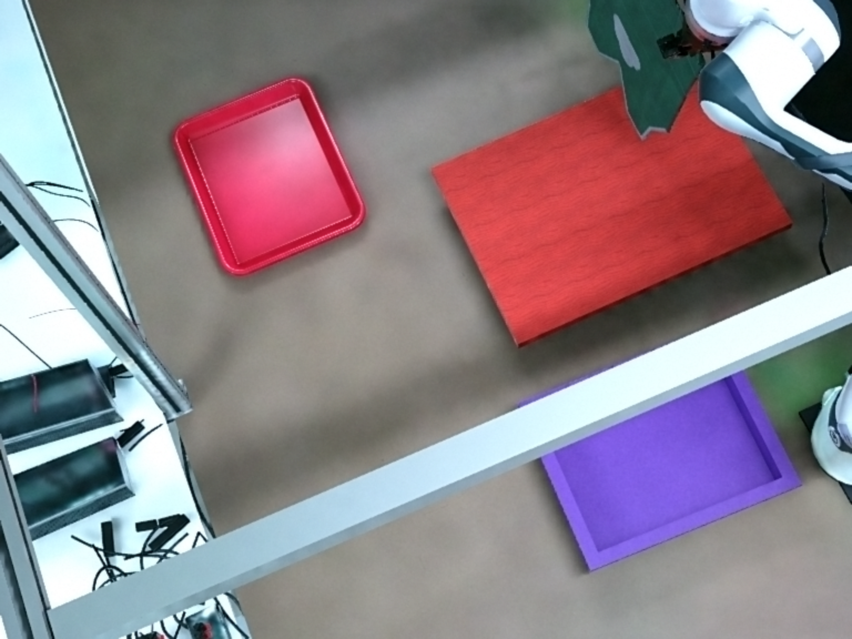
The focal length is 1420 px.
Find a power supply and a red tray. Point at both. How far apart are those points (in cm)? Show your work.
Power supply: at (64, 489), depth: about 230.9 cm
Red tray: at (272, 180), depth: about 253.8 cm
Difference in the image plane: about 61.3 cm
Depth difference = 253.8 - 230.9 = 22.9 cm
Total distance = sqrt(difference in the image plane^2 + depth difference^2) = sqrt(61.3^2 + 22.9^2) = 65.4 cm
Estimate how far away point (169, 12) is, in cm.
270.4
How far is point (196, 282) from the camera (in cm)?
248.0
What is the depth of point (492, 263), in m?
2.354
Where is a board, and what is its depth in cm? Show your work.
Pixel: (604, 234)
Opposite edges: (473, 258), (742, 140)
Apparent span = sqrt((742 - 473)^2 + (258 - 140)^2) = 294 px
Physical span: about 49.8 cm
Depth = focal length * physical span / apparent span = 1420 * 49.8 / 294 = 240.5 cm
